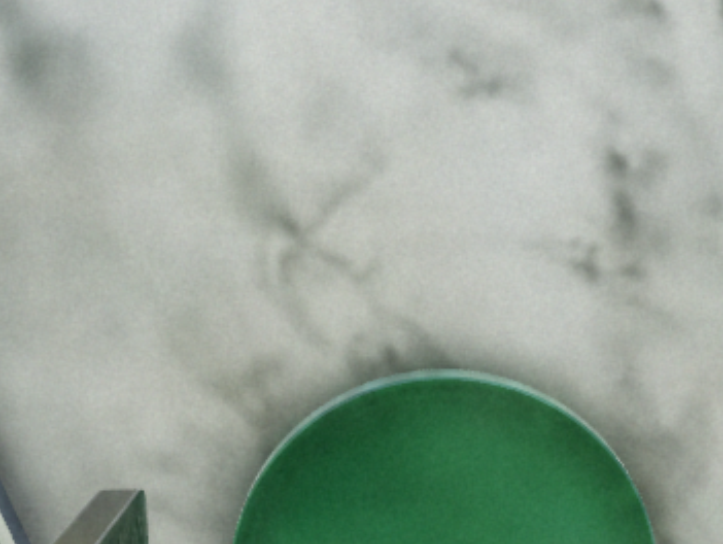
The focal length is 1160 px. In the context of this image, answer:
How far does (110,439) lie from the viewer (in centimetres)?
23.6

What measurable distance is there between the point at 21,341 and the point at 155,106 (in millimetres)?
54

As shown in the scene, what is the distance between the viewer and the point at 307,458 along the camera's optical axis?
0.747ft

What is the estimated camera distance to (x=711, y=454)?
232 millimetres

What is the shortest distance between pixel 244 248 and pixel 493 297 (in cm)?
5.0

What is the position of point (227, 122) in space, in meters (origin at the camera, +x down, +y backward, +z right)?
(-0.029, -0.228, -0.026)

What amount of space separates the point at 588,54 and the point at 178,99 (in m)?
0.079

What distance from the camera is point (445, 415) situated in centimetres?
22.6

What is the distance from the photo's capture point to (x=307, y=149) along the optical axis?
22.8 centimetres

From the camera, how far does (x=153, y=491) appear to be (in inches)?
9.32

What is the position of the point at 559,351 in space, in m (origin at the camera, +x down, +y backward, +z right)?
(0.016, -0.231, 0.040)

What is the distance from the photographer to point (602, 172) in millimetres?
227

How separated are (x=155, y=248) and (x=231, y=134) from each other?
0.089 ft

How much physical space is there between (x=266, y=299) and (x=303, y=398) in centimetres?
2.1

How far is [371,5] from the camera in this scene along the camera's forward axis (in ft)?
0.737

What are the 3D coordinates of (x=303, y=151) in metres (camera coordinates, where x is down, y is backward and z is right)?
(-0.023, -0.228, -0.011)

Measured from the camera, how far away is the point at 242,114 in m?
0.228

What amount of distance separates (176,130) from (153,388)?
52mm
